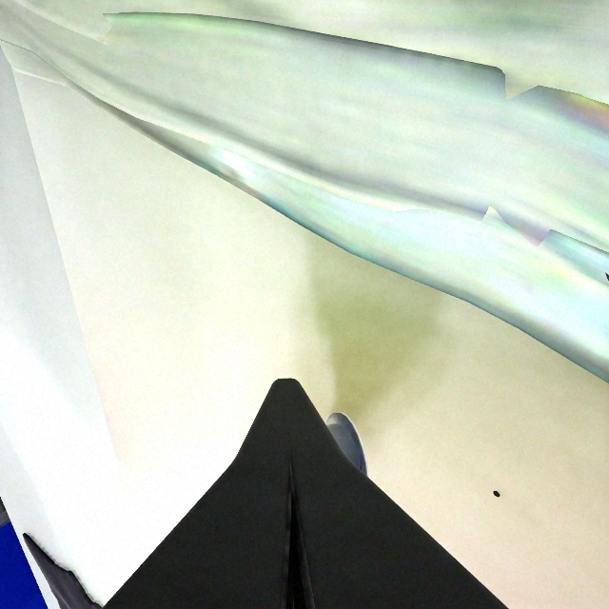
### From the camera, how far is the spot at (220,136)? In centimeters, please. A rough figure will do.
9 cm.

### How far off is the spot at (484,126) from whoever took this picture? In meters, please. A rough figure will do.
0.07 m.

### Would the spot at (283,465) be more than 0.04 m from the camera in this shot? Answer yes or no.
Yes.

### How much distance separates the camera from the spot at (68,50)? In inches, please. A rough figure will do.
4 in.

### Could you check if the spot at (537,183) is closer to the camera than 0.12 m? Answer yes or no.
Yes.

